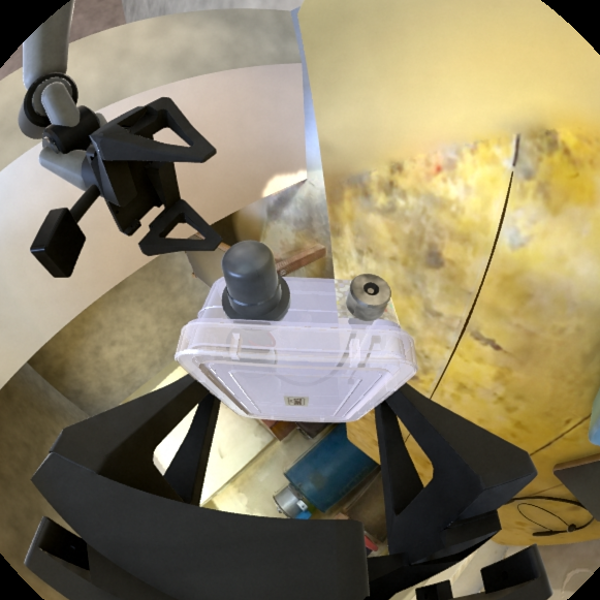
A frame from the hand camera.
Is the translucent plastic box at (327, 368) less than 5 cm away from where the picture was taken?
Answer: No.
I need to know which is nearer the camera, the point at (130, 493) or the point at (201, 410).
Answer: The point at (130, 493).
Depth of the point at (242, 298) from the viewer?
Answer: 6.5 cm.
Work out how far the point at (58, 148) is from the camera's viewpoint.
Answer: 15.2 cm.
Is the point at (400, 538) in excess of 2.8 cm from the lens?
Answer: Yes.
